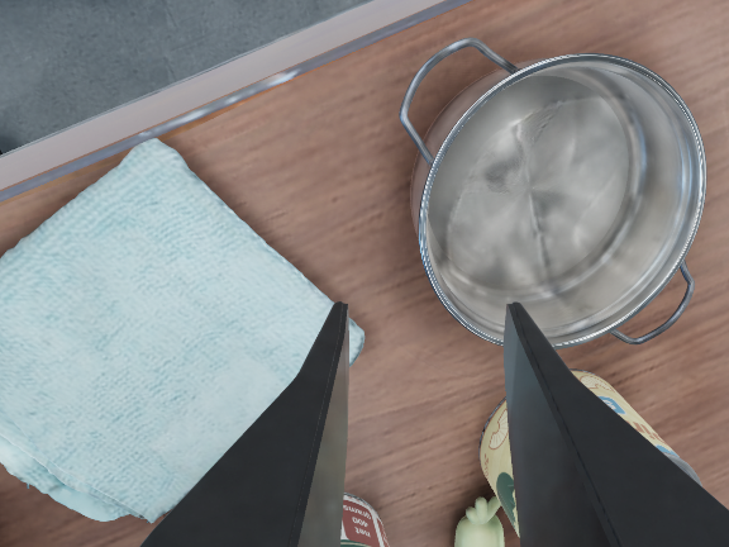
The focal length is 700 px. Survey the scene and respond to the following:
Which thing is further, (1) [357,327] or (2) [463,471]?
(2) [463,471]

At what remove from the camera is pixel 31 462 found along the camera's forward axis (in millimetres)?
250

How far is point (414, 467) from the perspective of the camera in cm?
28.9

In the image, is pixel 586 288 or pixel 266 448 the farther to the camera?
pixel 586 288

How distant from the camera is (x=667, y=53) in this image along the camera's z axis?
0.239 meters

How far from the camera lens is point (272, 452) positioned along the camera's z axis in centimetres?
10.3

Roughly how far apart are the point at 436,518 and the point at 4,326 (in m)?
0.188

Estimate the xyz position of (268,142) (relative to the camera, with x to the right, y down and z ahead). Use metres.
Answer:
(-0.031, -0.042, 0.224)

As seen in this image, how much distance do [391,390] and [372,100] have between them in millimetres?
112

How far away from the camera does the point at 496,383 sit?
0.918 ft

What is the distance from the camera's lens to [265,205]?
0.761ft

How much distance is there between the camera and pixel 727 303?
0.288m

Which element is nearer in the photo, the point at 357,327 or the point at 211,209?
the point at 211,209

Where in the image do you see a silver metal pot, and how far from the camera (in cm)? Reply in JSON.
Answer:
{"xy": [615, 143], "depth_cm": 24.7}

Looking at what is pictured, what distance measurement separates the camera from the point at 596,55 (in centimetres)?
20.0

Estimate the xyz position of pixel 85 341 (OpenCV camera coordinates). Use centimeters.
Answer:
(-9.0, 2.2, 22.9)

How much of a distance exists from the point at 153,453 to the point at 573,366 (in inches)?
6.58
